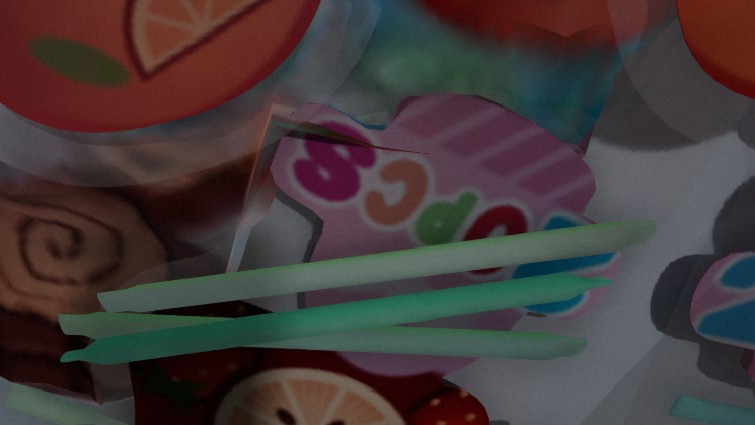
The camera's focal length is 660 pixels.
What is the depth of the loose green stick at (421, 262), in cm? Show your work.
True size ~ 7.8 cm
Edges: (101, 305), (654, 231)
Size in pixels = sqrt((654 - 101)**2 + (305 - 231)**2) = 558 px
Depth = focal length * true size / size in pixels = 660 * 7.8 / 558 = 9.2 cm
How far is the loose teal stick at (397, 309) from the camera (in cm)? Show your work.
True size ~ 7.8 cm
Edges: (60, 357), (609, 280)
Size in pixels = sqrt((609 - 60)**2 + (357 - 280)**2) = 554 px
Depth = focal length * true size / size in pixels = 660 * 7.8 / 554 = 9.3 cm
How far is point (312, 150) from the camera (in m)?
0.089
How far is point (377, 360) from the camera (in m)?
0.103
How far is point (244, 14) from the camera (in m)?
0.073
